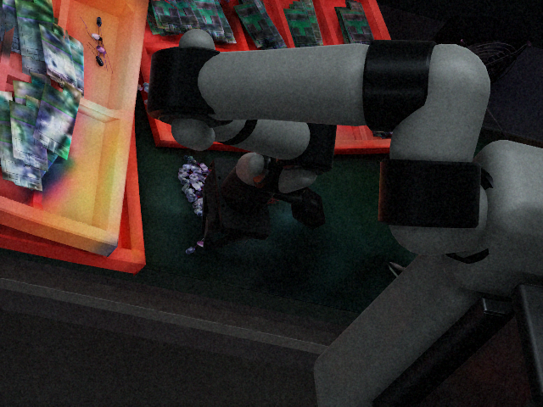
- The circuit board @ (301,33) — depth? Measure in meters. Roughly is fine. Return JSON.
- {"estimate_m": 2.7}
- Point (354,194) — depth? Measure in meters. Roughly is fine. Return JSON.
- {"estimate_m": 2.6}
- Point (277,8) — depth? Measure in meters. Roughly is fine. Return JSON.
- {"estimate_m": 2.7}
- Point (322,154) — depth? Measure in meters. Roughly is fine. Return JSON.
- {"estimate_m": 2.2}
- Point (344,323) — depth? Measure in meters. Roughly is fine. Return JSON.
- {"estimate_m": 2.6}
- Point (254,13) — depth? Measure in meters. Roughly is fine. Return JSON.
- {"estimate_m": 2.7}
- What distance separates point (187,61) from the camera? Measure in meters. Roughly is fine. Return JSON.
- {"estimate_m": 2.0}
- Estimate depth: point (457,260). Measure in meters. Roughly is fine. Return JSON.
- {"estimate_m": 2.0}
